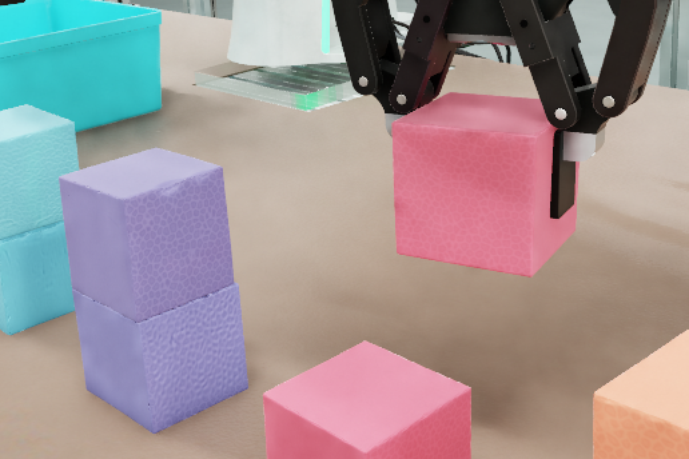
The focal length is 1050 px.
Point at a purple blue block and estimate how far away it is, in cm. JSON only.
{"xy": [191, 356], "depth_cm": 51.3}
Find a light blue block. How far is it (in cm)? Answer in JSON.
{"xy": [28, 144], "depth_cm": 60.3}
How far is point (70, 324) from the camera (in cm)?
62.9
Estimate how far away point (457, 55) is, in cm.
123.4
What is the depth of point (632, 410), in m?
0.286
